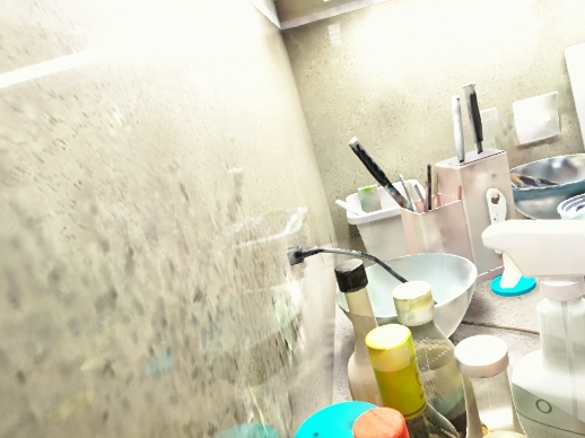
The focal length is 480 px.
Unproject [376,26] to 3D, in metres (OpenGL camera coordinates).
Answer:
(0.215, 0.483, -1.213)

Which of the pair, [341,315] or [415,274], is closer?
[415,274]

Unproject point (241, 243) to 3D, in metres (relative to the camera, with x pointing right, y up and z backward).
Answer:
(-0.044, -0.022, -0.424)

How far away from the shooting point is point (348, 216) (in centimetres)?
110.5

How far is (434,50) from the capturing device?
3.974 ft

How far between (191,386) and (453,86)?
1162 mm

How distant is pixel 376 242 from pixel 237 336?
787 millimetres

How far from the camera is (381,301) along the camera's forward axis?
2.711ft

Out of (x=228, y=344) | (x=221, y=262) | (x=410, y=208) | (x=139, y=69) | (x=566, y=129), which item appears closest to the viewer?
(x=139, y=69)

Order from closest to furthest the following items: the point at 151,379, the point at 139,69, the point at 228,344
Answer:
1. the point at 151,379
2. the point at 139,69
3. the point at 228,344

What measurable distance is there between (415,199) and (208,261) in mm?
951

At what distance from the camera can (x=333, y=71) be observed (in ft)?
4.108

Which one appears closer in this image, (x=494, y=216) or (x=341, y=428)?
(x=341, y=428)

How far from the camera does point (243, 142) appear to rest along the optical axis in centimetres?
52.8

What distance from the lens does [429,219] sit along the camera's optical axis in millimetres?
831

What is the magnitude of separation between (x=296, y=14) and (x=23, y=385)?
1.209 meters

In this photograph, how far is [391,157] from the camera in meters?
1.293

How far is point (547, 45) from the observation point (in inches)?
46.37

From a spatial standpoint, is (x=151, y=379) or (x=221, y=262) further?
(x=221, y=262)

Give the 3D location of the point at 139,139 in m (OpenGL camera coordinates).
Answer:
(-0.085, 0.044, -0.283)

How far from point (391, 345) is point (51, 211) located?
0.194m

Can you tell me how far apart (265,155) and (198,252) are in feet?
1.081

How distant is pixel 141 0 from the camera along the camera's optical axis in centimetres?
34.4
